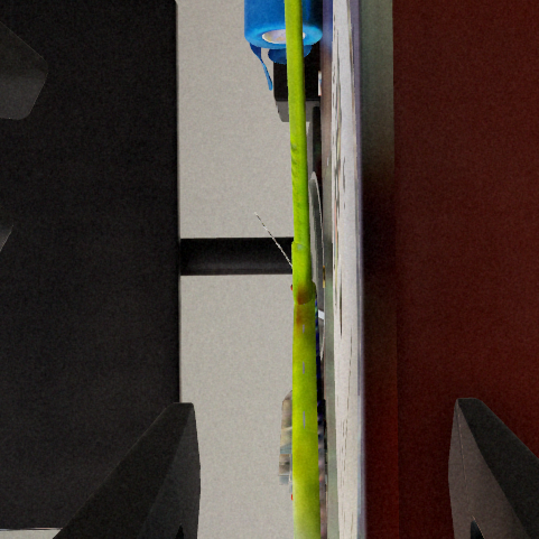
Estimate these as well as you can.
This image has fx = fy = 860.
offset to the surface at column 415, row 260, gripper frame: right 1.5 cm, up 0.8 cm and forward 2.9 cm
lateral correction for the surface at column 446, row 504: right
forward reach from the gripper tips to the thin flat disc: 4.9 cm
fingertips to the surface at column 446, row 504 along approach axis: 1.0 cm
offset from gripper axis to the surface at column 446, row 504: right 1.9 cm and down 2.5 cm
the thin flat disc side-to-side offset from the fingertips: right 0.4 cm
